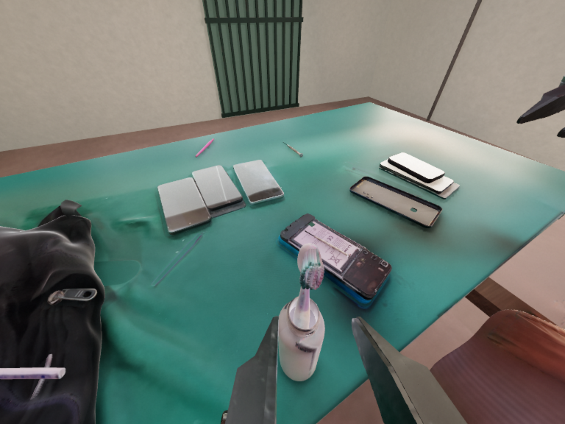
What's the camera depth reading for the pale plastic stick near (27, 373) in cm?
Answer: ~18.0 cm
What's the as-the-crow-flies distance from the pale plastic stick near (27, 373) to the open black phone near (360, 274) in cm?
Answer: ~34.5 cm
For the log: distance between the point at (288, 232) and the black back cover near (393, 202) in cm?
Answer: ~24.6 cm
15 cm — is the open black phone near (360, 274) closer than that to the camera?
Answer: no
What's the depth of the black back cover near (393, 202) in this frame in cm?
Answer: ~46.3 cm
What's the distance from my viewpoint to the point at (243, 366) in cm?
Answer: ~7.1 cm
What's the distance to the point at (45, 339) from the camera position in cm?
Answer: ~22.0 cm
